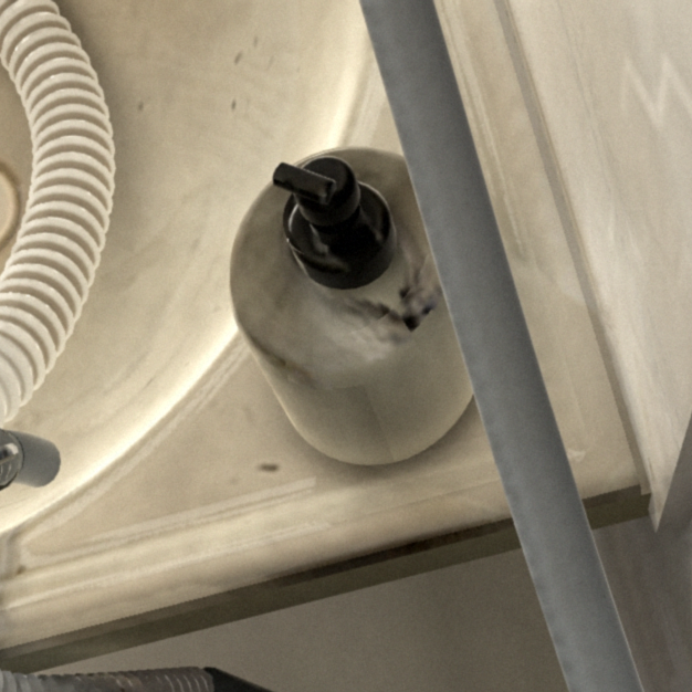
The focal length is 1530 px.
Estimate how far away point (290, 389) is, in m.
0.459
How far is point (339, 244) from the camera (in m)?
0.413
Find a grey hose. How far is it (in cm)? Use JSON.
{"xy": [567, 549], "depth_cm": 31.6}
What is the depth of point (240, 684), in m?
0.609
